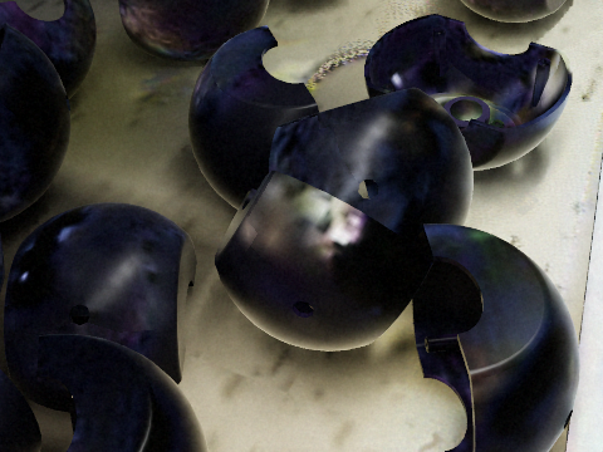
Relative to the black speaker half shell at (x=289, y=265), the speaker housing at (x=14, y=148) is further back by 6.9 centimeters.
Relative to pixel (x=562, y=324), pixel (x=397, y=422) is further back by 4.2 centimeters.
Relative to pixel (x=412, y=242), pixel (x=253, y=54) is further back by 5.0 centimeters.
Pixel (x=172, y=318) lies at roughly 32.0 centimeters from the camera.
In the real scene, pixel (x=271, y=126) and the black speaker half shell at (x=289, y=265) are separated by 8.0 centimeters, point to point.
In the comparison between pixel (x=271, y=126) and pixel (x=45, y=343), the closer to the camera is pixel (x=45, y=343).
